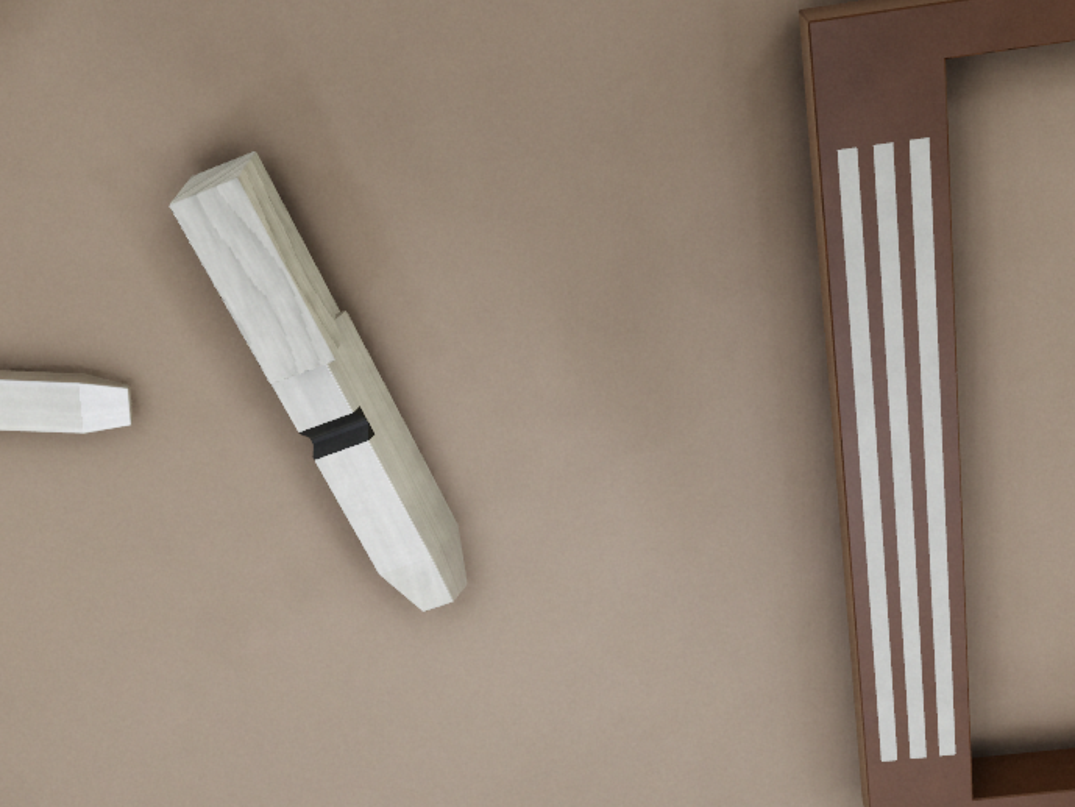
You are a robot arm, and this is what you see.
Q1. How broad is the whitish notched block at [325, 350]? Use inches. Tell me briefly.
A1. Just about 0.7 inches.

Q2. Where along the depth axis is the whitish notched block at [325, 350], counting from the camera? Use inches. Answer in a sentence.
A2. It's about 8.4 inches away.

